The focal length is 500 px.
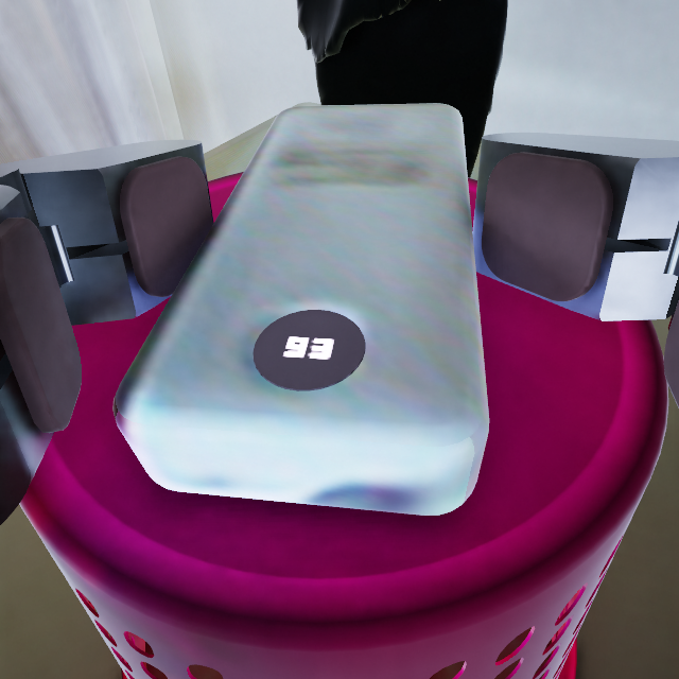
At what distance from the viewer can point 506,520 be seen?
0.107 metres

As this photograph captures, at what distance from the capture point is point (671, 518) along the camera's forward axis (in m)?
0.360

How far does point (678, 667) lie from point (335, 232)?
344mm

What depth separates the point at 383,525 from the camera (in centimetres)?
10.7

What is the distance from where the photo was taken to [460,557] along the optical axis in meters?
0.101

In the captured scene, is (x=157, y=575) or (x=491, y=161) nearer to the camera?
(x=157, y=575)

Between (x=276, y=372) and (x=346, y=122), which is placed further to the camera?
(x=346, y=122)

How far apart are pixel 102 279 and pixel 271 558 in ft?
0.227

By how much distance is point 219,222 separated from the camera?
0.429 ft

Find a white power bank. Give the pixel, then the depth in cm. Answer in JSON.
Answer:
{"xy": [387, 387], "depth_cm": 8.7}

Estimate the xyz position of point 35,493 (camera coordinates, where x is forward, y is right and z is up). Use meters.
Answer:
(0.113, -0.068, -0.035)

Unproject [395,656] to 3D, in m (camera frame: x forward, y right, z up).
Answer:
(0.096, 0.011, -0.060)

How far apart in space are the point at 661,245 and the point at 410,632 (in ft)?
0.293

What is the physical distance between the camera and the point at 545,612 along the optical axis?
4.26 inches

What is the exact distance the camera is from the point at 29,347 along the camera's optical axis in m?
0.066

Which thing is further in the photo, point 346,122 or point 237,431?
point 346,122

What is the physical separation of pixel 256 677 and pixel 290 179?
0.123 m

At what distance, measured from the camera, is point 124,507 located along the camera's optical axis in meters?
0.111
